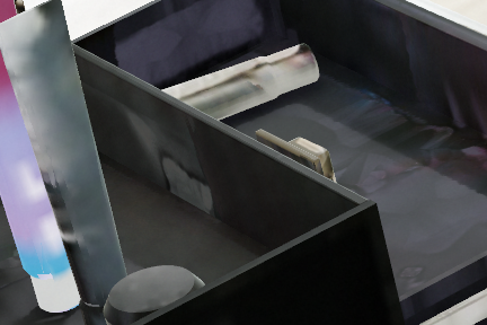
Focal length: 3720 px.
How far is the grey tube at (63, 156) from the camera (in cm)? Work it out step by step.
Physical size ~ 2.8 cm
Edge pixels: (37, 163), (96, 148)
Apparent size = sqrt((96 - 37)**2 + (163 - 148)**2) = 61 px
Depth = focal length * physical size / apparent size = 3720 * 2.8 / 61 = 170.8 cm
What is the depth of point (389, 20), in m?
1.950
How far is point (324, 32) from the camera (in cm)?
202.4
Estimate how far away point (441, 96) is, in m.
1.937
